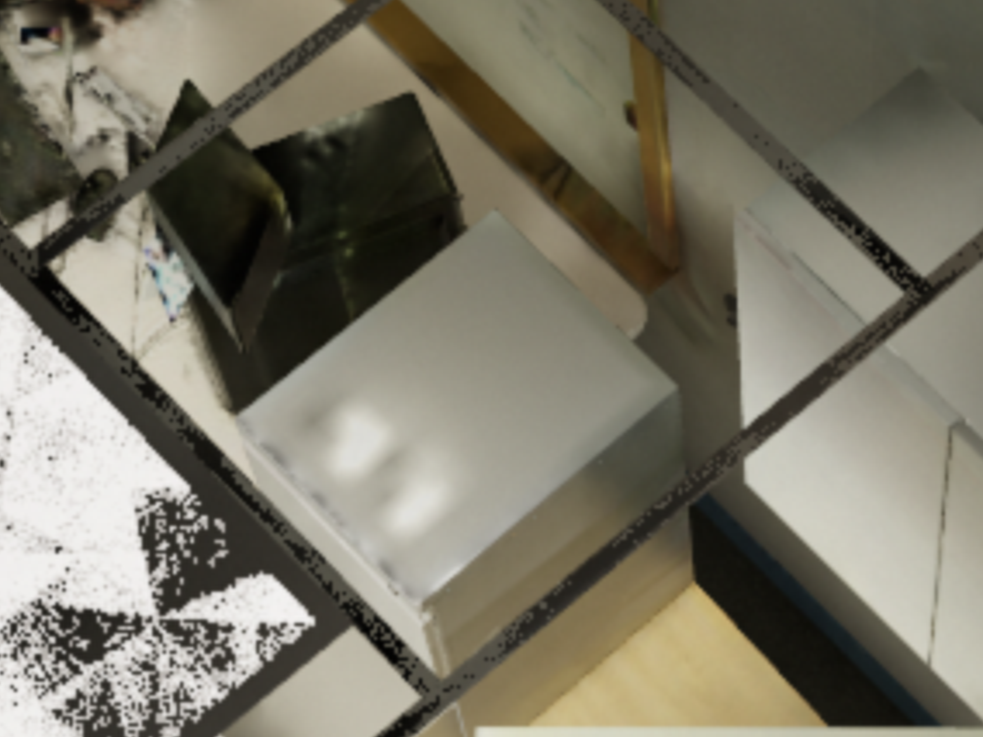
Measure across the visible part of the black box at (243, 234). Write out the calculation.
Actual size: about 18.1 cm
Edge pixels: (190, 270), (286, 206)
Size in the image = sqrt((286 - 190)^2 + (270 - 206)^2) = 115 px
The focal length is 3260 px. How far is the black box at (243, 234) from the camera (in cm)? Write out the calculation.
Depth = focal length * actual size / size in the image = 3260 * 18.1 / 115 = 513.1 cm
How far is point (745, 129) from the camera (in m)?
3.18
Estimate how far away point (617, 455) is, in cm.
444.9
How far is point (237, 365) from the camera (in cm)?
523.7
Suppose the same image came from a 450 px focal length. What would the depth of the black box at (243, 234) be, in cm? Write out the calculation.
Depth = focal length * actual size / size in the image = 450 * 18.1 / 115 = 70.8 cm
